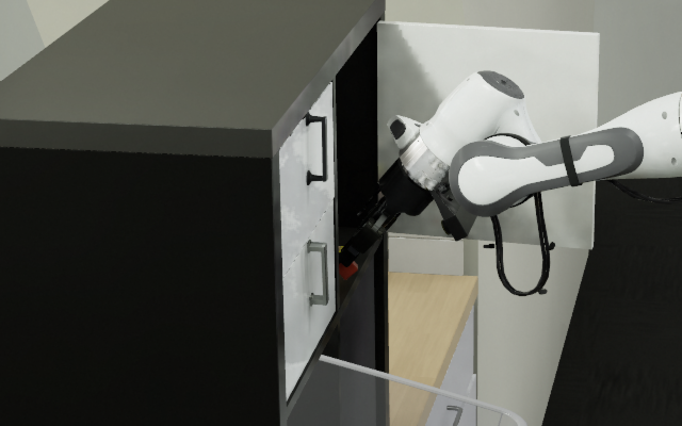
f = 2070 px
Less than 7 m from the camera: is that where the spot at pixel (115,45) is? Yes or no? yes
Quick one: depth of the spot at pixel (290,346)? 2.58 m
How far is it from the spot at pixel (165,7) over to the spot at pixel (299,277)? 0.58 m
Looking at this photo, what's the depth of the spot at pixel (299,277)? 2.62 m
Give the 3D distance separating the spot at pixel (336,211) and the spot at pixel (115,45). 0.37 m
